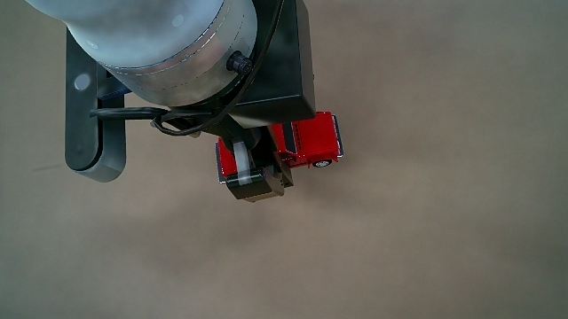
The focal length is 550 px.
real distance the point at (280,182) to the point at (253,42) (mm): 141
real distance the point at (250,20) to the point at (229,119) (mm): 72
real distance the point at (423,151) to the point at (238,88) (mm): 266
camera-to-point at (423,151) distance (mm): 531
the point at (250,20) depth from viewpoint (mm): 297
